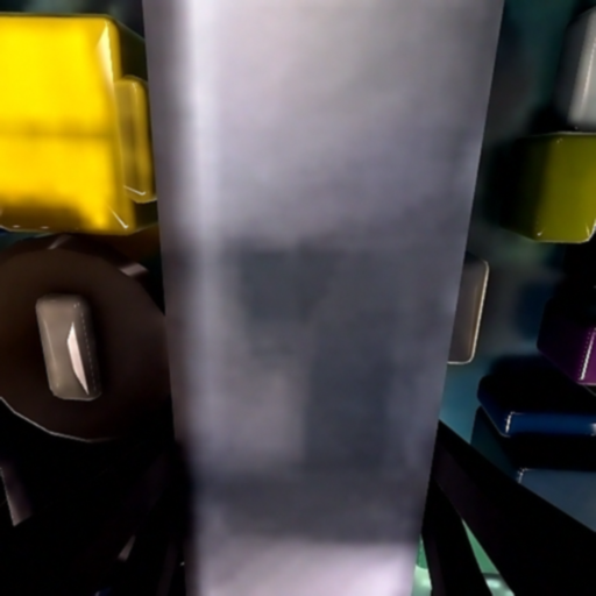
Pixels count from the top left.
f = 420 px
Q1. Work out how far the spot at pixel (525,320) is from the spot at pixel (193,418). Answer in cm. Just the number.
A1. 12

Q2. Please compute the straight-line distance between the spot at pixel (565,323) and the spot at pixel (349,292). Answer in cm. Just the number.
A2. 9

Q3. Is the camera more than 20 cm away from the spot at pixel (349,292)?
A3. no

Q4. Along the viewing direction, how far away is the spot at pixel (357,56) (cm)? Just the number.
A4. 7

